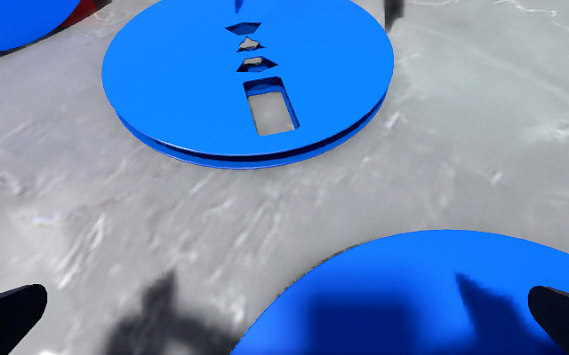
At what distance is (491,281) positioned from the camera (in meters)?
0.106

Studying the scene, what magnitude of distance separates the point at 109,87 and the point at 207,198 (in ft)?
0.296

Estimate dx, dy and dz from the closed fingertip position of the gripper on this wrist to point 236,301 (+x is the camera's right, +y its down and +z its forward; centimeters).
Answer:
(-1.9, 2.5, 4.5)

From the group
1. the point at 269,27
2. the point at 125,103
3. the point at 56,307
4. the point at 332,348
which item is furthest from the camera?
the point at 269,27

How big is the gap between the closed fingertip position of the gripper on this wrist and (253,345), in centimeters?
3.2

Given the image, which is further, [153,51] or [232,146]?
[153,51]

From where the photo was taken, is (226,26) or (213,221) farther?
(226,26)

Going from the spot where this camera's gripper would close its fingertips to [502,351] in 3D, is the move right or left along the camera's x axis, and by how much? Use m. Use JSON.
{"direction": "right", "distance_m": 0.063}

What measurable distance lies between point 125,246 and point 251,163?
67 mm

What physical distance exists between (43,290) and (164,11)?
0.704 ft

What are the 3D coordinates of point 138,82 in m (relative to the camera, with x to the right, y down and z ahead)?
(-0.083, -0.053, 0.183)

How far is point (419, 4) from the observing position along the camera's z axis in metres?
0.255

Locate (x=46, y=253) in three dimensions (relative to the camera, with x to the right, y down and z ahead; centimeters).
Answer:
(-10.1, 3.2, 13.8)

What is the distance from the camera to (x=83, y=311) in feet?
0.407

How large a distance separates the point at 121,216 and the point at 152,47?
4.46 inches

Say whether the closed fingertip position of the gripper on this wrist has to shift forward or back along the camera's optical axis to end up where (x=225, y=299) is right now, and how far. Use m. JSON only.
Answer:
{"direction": "forward", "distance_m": 0.045}

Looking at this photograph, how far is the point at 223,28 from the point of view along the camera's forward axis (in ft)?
0.703

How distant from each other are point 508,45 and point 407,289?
0.208m

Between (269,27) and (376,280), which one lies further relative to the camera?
(269,27)

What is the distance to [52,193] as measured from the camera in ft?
0.510

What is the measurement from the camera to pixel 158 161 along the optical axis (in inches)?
6.53

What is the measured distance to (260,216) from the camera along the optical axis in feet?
0.483

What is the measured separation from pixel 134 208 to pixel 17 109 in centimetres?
10.9

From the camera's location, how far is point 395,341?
96mm

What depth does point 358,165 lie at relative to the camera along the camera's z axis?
16.4cm

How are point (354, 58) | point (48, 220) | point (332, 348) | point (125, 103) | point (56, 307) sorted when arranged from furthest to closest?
point (354, 58)
point (125, 103)
point (48, 220)
point (56, 307)
point (332, 348)

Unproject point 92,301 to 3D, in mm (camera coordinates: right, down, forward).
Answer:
(-75, 48, 126)
